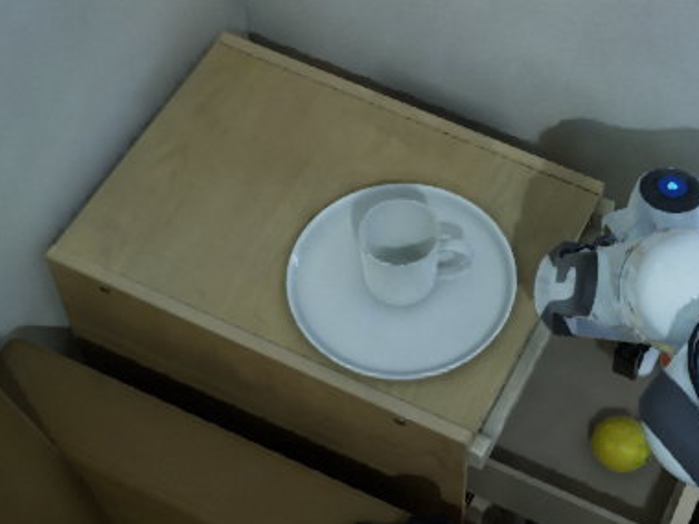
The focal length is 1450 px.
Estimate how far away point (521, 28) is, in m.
1.796
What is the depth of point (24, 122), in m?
1.597
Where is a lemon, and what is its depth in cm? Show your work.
Location: (628, 447)
Endpoints: (609, 417), (630, 472)
Size in the image = sqrt((630 - 609)^2 + (472 - 417)^2) = 59 px
Real size: about 6.9 cm
Distance = focal length * real size / size in the image = 1450 * 6.9 / 59 = 169.6 cm
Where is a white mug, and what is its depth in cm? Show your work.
Location: (400, 280)
Endpoints: (383, 202), (432, 287)
Size in the image = sqrt((432 - 383)^2 + (287 - 202)^2) = 98 px
Real size: about 11.3 cm
Distance = focal length * real size / size in the image = 1450 * 11.3 / 98 = 167.2 cm
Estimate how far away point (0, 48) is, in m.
1.503
